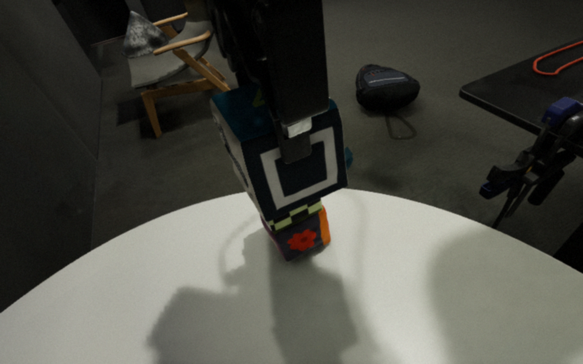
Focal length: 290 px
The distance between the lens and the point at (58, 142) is one hundred sixty-three centimetres.
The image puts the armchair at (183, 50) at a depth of one hundred eighty-five centimetres.
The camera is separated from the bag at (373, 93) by one hundred eighty-three centimetres.
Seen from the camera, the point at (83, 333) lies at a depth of forty centimetres.
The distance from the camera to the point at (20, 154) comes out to one hundred twenty-six centimetres.
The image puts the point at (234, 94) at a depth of twenty-three centimetres.
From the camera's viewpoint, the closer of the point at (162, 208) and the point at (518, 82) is the point at (518, 82).
